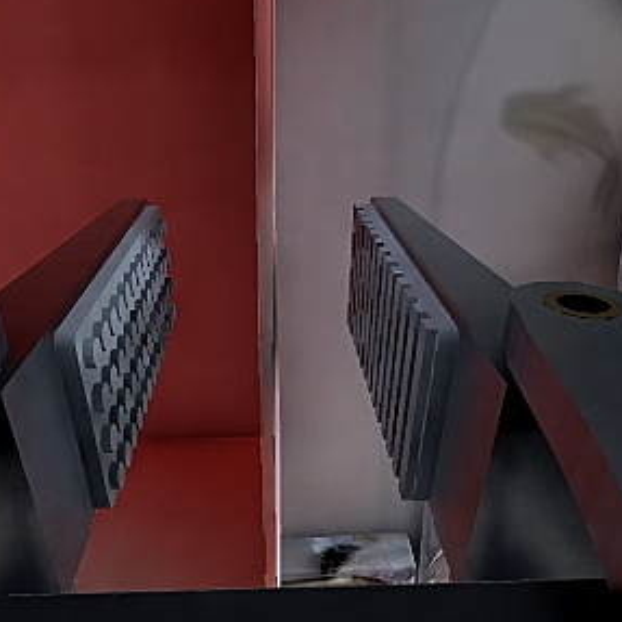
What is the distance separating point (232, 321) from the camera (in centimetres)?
20.8

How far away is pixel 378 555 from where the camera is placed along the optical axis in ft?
0.785

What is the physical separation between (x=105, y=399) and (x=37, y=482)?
0.013 meters

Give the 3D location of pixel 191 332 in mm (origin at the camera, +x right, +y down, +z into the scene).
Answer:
(-44, 10, 209)

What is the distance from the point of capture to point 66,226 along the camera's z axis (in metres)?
0.193

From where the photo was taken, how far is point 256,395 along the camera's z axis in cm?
22.0

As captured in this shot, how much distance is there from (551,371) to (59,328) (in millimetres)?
43

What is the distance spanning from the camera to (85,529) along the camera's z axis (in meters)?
0.058

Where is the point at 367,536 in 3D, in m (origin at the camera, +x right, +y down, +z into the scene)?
(0.025, 0.105, 0.251)

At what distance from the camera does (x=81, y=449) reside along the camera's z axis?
0.058 m

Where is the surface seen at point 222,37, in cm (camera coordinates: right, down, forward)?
(-2.6, -7.2, 17.7)

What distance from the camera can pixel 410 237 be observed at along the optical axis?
3.26 inches

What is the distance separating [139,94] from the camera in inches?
7.12

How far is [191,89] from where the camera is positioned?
181 millimetres
